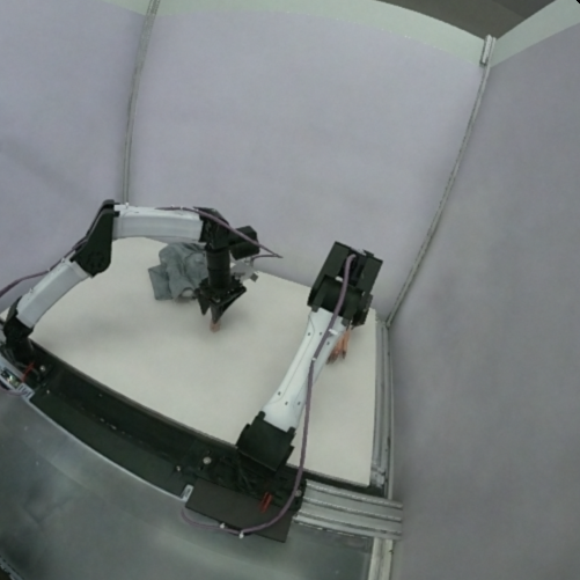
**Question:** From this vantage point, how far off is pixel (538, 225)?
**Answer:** 358mm

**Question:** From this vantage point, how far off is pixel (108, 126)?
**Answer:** 887mm

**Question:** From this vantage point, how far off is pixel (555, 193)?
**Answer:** 321mm

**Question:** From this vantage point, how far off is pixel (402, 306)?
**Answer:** 1039mm

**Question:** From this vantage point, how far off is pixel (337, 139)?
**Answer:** 892mm

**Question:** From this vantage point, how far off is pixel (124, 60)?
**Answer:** 783mm

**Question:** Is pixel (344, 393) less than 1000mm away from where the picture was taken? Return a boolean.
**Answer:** True

